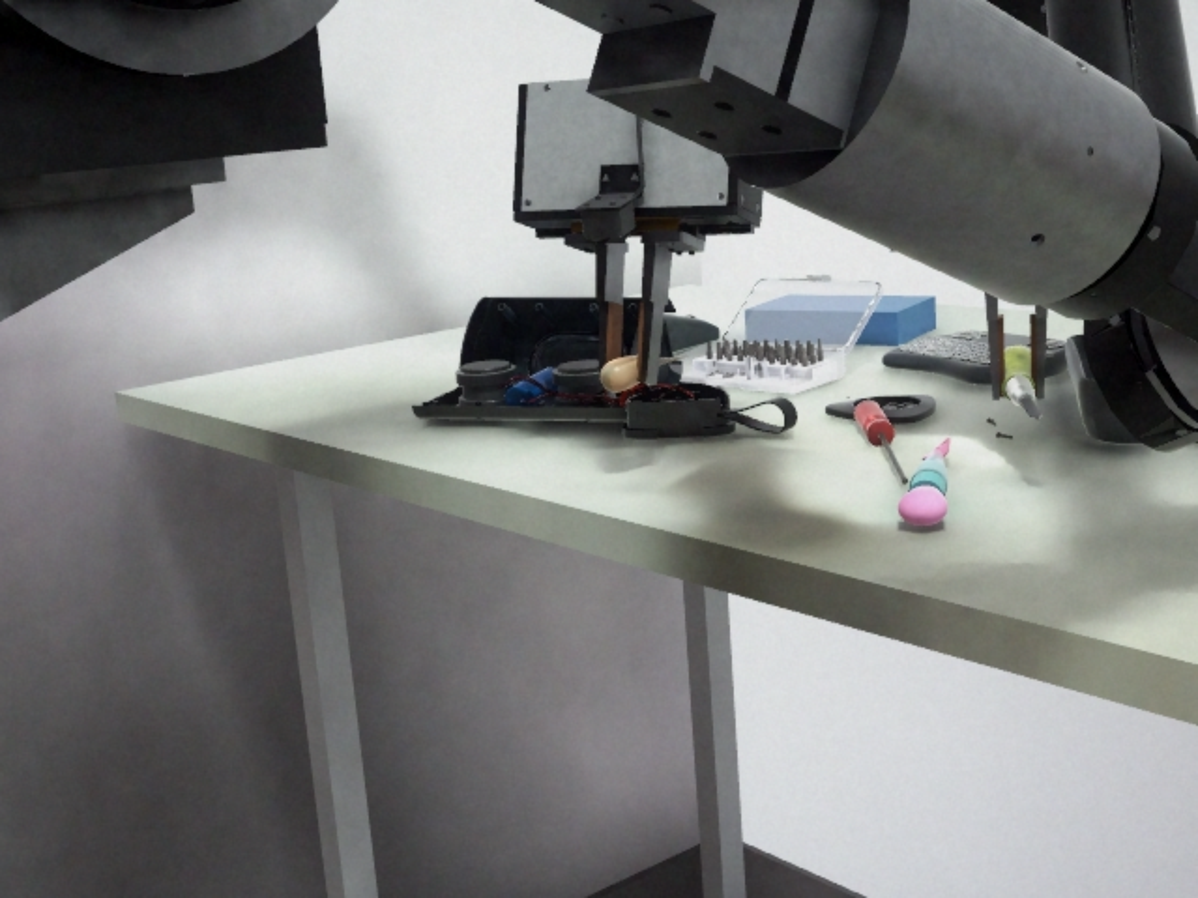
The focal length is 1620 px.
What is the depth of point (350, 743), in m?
1.51
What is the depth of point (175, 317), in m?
1.41
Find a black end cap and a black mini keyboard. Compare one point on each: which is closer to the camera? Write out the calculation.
Black end cap: pixel (708, 420), depth ≈ 105.2 cm
Black mini keyboard: pixel (972, 345), depth ≈ 120.5 cm
Comparison: 105.2 < 120.5
Answer: black end cap
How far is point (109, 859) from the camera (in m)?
1.45
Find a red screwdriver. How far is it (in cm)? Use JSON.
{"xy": [869, 412], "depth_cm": 101.6}
